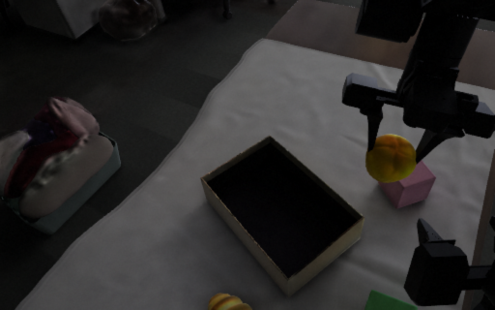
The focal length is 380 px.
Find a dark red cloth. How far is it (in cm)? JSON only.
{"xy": [17, 182], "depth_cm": 153.2}
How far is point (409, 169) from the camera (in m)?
0.521
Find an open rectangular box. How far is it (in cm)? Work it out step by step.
Location: (271, 222)
Endpoints: (239, 153), (330, 262)
Size in the image = sqrt((330 - 239)^2 + (262 - 153)^2) = 142 px
Actual size ≈ 24.8 cm
Distance = focal length * actual size / size in the image = 380 * 24.8 / 142 = 66.4 cm
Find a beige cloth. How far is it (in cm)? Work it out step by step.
Location: (59, 170)
Endpoints: (22, 214), (100, 135)
Size in the image = sqrt((100 - 22)^2 + (214 - 135)^2) = 111 px
Actual size ≈ 43.1 cm
Distance = focal length * actual size / size in the image = 380 * 43.1 / 111 = 147.5 cm
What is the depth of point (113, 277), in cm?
62.6
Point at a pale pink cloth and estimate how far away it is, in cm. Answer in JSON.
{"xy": [67, 114], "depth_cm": 177.3}
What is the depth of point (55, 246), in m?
1.561
